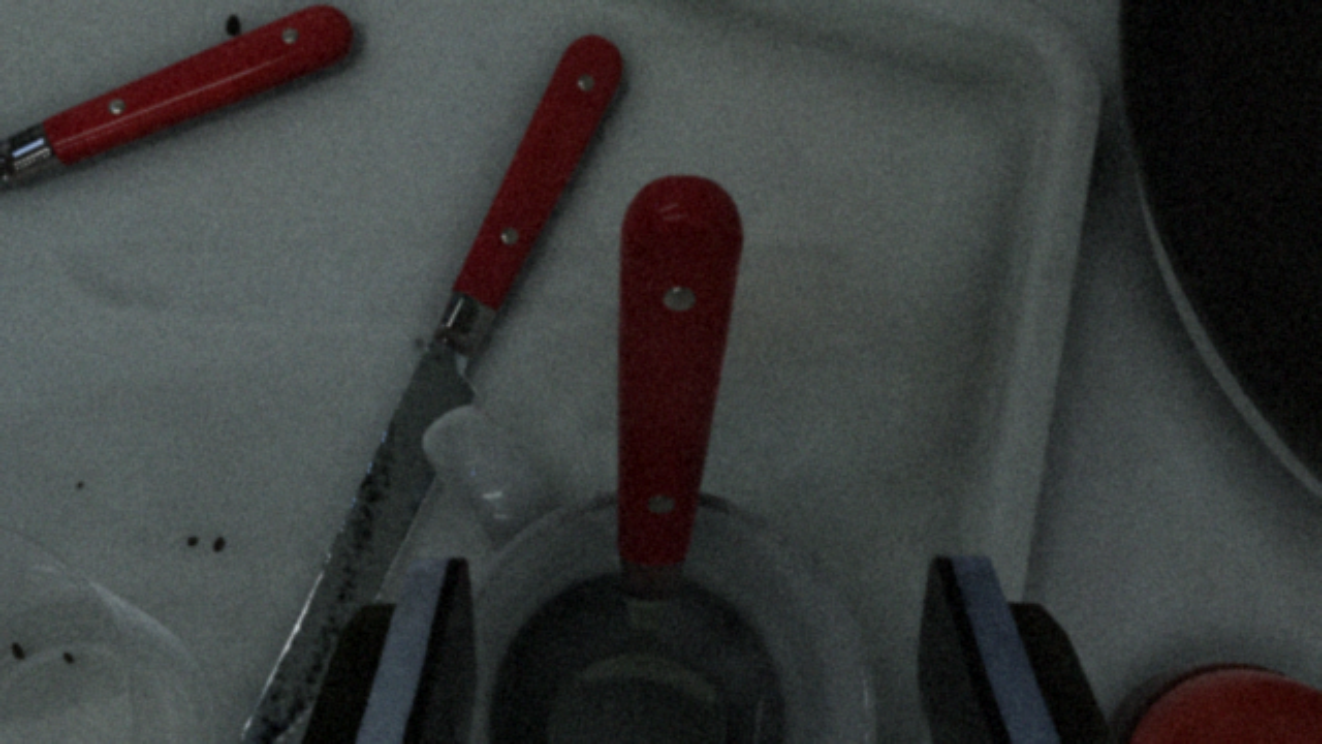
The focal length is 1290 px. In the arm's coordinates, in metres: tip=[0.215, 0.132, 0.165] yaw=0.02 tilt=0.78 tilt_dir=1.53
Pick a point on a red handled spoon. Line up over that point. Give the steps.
Red handled spoon: at (697, 246)
Spot straight below the gripper: (648, 666)
Error right in the image ≈ 0.001 m
Error up in the image ≈ 0.050 m
Image right, in the arm's axes = (cos(yaw), sin(yaw)) = (cos(0.02), sin(0.02)) = (1.000, 0.020)
Image up, in the arm's axes = (-sin(yaw), cos(yaw)) = (-0.020, 1.000)
Move = error right * image right + error up * image up = 0.001 * (1.000, 0.020) + 0.050 * (-0.020, 1.000) = (0.000, 0.050) m
Goal = tip + move = (0.215, 0.132) + (0.000, 0.050) = (0.215, 0.182) m
Distance to move = sqrt(0.000^2 + 0.050^2) = 0.050 m
Lined up before the move (within 0.02 m)? 0.050 >= 0.02, so no
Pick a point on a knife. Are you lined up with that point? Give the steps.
Knife: at (564, 104)
Spot straight below the gripper: (648, 666)
Error right in the image ≈ -0.022 m
Error up in the image ≈ 0.153 m
Image right, in the arm's axes = (cos(yaw), sin(yaw)) = (cos(0.02), sin(0.02)) = (1.000, 0.020)
Image up, in the arm's axes = (-sin(yaw), cos(yaw)) = (-0.020, 1.000)
Move = error right * image right + error up * image up = -0.022 * (1.000, 0.020) + 0.153 * (-0.020, 1.000) = (-0.025, 0.153) m
Goal = tip + move = (0.215, 0.132) + (-0.025, 0.153) = (0.190, 0.285) m
Distance to move = sqrt((-0.025)^2 + 0.153^2) = 0.155 m
Lined up (within 0.02 m)? 0.155 >= 0.02, so no
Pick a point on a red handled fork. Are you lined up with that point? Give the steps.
Red handled fork: at (255, 52)
Spot straight below the gripper: (648, 666)
Error right in the image ≈ -0.107 m
Error up in the image ≈ 0.167 m
Image right, in the arm's axes = (cos(yaw), sin(yaw)) = (cos(0.02), sin(0.02)) = (1.000, 0.020)
Image up, in the arm's axes = (-sin(yaw), cos(yaw)) = (-0.020, 1.000)
Move = error right * image right + error up * image up = -0.107 * (1.000, 0.020) + 0.167 * (-0.020, 1.000) = (-0.110, 0.165) m
Goal = tip + move = (0.215, 0.132) + (-0.110, 0.165) = (0.105, 0.297) m
Distance to move = sqrt((-0.110)^2 + 0.165^2) = 0.198 m
Lined up (within 0.02 m)? 0.198 >= 0.02, so no
